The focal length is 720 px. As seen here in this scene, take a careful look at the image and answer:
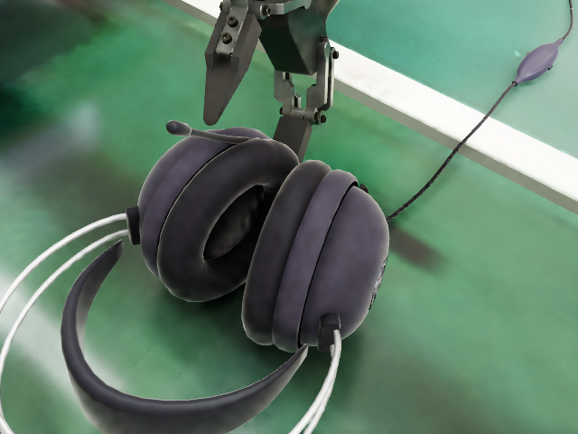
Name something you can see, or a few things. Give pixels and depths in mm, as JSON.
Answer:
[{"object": "dark headset", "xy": [268, 221], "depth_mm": 351}]

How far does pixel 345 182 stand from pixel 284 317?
0.249 ft

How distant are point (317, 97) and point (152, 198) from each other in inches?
5.91

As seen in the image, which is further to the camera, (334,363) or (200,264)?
(200,264)

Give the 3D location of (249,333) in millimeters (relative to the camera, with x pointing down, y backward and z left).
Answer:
(60, -372, 20)

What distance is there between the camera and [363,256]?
1.164 feet

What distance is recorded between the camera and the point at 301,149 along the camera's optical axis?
1.550ft

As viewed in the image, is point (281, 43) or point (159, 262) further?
point (281, 43)

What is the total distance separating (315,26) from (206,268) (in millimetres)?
167

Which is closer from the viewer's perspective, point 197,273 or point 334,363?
point 334,363

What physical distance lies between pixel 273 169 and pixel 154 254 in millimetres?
78

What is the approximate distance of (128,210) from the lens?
39.2 centimetres

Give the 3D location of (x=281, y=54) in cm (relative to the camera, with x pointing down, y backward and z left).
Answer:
(-9.9, -44.1, 0.5)

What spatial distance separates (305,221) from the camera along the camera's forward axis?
1.141ft

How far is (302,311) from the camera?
1.152 ft

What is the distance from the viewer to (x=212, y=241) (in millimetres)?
410

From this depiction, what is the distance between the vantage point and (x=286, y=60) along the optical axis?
0.446 m

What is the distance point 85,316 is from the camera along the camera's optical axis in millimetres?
366
